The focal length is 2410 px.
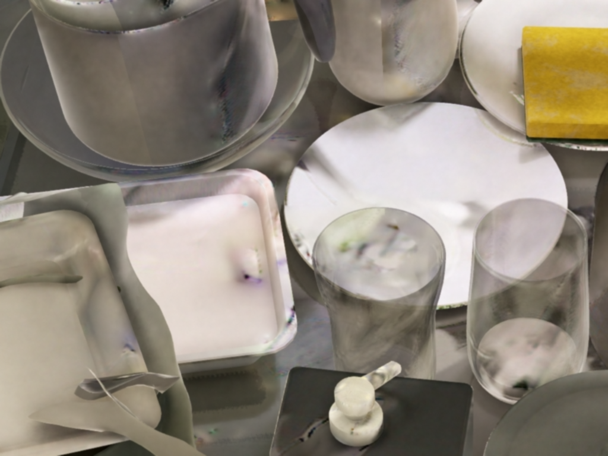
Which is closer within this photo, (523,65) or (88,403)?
(88,403)

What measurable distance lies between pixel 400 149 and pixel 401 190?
36 millimetres

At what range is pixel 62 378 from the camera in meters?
1.326

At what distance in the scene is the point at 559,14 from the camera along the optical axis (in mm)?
1682

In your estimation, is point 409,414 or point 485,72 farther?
point 485,72

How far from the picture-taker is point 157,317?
131.8 centimetres

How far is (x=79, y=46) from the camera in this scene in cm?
153.2

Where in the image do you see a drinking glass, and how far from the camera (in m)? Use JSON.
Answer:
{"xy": [509, 315], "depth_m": 1.390}

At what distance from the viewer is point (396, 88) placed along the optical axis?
1608 mm

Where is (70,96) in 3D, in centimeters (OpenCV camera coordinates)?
(-15.4, -8.7, 158.6)

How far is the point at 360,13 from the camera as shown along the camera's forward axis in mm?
1570

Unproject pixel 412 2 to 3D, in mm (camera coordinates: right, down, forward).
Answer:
(70, -146, 1562)

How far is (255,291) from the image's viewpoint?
1493 mm

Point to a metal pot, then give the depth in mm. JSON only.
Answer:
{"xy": [171, 93], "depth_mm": 1551}

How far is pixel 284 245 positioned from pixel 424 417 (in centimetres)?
26.7

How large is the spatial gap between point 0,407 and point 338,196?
1.142 ft

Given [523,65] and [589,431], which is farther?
[523,65]

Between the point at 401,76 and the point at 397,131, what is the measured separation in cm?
3.8

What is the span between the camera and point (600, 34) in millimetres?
1642
